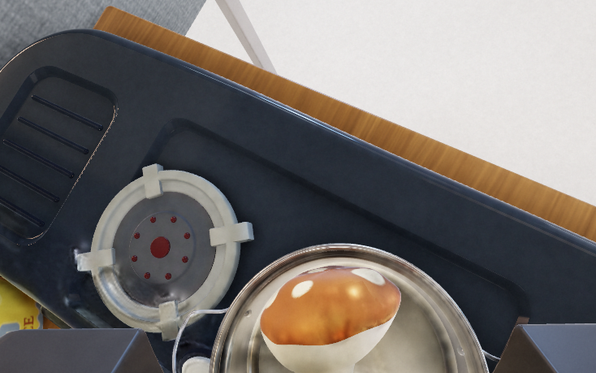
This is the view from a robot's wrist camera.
the mushroom seen at (304, 326) z-depth (centimeters): 12
the spot at pixel (392, 357)/the spot at pixel (443, 159) farther from lens: spot at pixel (443, 159)
depth to the spot at pixel (496, 143) (centimeters): 87
nearest pick (the spot at pixel (219, 19), the spot at pixel (29, 61)): spot at pixel (29, 61)
distance from camera to the spot at pixel (141, 147) (centimeters): 21
camera-to-spot at pixel (64, 21) distance (centimeters): 29
